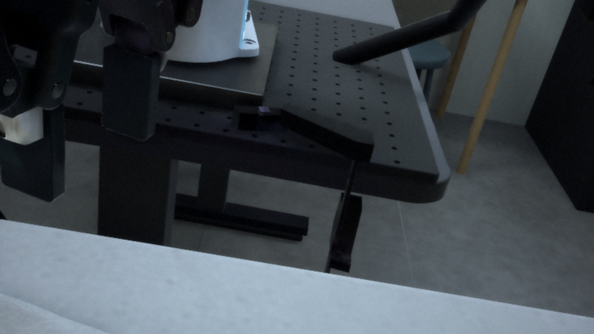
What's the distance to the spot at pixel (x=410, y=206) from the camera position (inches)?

81.9 inches from the camera.

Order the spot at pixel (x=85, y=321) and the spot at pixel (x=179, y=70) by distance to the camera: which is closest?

That would be the spot at pixel (x=85, y=321).

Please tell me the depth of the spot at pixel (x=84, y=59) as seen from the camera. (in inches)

It's roughly 26.0 inches from the lens.

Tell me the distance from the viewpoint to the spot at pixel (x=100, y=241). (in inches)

13.0 inches from the camera.

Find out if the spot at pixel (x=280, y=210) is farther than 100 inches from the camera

No

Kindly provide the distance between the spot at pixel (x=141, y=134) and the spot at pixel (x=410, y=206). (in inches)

Best guess: 74.0 inches.

